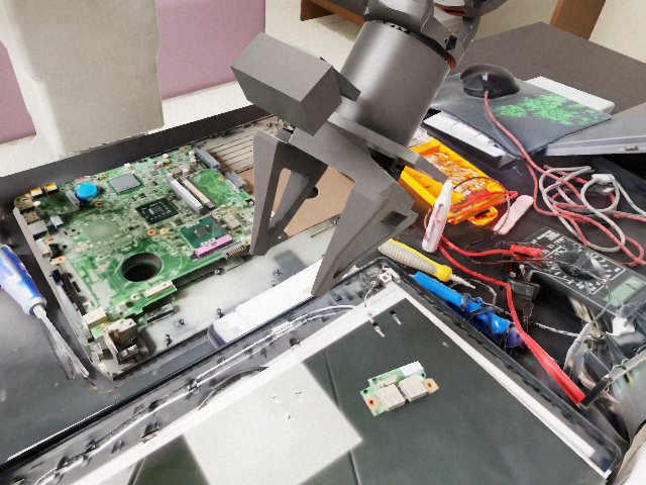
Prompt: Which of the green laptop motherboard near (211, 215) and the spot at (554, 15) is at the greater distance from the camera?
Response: the spot at (554, 15)

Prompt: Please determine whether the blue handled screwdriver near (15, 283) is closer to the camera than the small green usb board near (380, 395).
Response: no

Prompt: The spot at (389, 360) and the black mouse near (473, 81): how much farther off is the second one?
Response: 37.8 centimeters

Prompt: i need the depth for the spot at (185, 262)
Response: 49.0 centimeters

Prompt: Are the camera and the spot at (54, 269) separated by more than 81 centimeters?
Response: no

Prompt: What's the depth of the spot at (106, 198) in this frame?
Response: 54.8 centimeters

